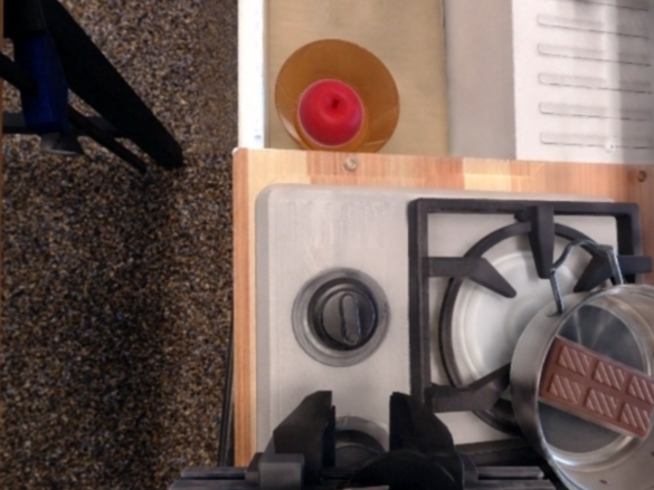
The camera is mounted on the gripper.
| camera-to-red apple at <320, 109> distance (cm) | 26.0 |
| range to the brown chocolate bar at <603, 387> (cm) | 17.2 |
| distant one of the spot at pixel <34, 128>, the stove knob at <340, 306> | spot at pixel <34, 128> |
| the spot at pixel <189, 182> range from camera (cm) | 72.1 |
| the spot at pixel <189, 182> to the brown chocolate bar at <603, 387> straight line (cm) | 68.7 |
| camera range to the spot at pixel <69, 97> (cm) | 70.8 |
| the spot at pixel <603, 411> camera range (cm) | 17.0 |
| farther from camera (the spot at pixel <373, 274> vs the spot at pixel <18, 472>) | spot at pixel <18, 472> |
